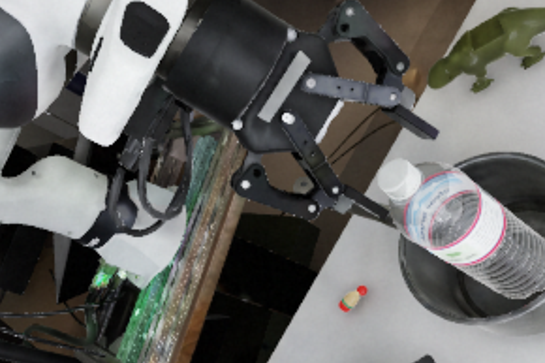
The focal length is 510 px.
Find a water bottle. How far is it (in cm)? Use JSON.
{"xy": [498, 264], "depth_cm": 39.4}
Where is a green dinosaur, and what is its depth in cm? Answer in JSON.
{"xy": [515, 32], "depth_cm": 51.7}
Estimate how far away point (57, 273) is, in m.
1.008
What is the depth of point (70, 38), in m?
0.284
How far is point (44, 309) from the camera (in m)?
1.297
